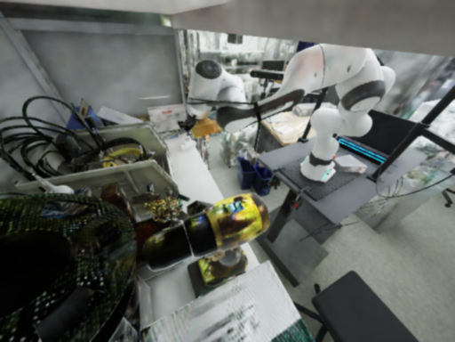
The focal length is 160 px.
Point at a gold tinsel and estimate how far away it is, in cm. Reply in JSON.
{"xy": [141, 203], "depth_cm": 32.5}
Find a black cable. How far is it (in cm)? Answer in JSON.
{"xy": [91, 154], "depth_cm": 42.4}
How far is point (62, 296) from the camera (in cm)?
13.7
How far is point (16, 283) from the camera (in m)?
0.174
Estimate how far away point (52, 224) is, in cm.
17.8
